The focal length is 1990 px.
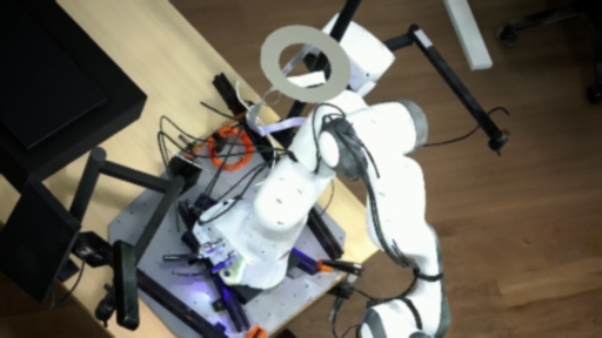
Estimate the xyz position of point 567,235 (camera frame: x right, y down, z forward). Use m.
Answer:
(0.742, 0.185, 5.543)

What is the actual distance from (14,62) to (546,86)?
199.8 centimetres

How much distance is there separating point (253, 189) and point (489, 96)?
146.2 centimetres

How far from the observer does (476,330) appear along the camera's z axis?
5295 mm

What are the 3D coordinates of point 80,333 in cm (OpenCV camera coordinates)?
(-55.1, 41.3, 497.6)

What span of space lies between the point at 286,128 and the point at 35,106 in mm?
586

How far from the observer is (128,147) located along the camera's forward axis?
443.2cm

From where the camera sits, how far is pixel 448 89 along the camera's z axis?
18.729 ft

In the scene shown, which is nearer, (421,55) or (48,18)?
(48,18)

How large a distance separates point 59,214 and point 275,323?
1.881 ft

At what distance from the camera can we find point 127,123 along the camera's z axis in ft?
14.56

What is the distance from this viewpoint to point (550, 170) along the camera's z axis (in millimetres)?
5650

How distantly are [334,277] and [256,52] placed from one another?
1354 millimetres

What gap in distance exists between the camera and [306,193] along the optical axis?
3966mm

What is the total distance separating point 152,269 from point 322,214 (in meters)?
0.43

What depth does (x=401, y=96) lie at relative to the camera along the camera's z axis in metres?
5.65

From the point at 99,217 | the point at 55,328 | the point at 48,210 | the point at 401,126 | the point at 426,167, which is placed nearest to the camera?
the point at 401,126

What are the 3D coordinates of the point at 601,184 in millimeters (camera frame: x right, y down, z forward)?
(856, 45, 5671)

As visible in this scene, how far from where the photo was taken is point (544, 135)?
571.3 cm

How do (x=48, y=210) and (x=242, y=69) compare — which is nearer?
(x=48, y=210)

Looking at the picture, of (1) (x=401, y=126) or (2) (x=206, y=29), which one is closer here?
(1) (x=401, y=126)

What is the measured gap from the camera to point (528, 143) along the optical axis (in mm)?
5681

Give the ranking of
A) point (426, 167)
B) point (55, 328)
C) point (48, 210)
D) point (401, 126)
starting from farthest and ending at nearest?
point (426, 167) > point (55, 328) > point (48, 210) > point (401, 126)
